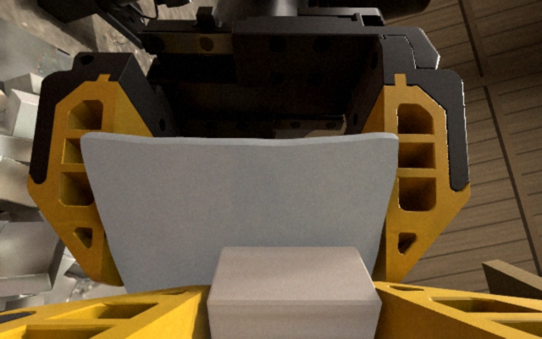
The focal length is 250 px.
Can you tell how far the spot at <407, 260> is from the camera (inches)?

About 2.8 in

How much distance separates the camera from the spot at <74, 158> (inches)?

About 3.2 in

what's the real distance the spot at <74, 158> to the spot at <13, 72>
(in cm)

About 23.3 cm

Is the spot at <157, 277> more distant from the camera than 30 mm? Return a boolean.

True

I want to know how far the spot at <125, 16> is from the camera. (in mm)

About 404 mm

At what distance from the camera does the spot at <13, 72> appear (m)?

About 0.222 m

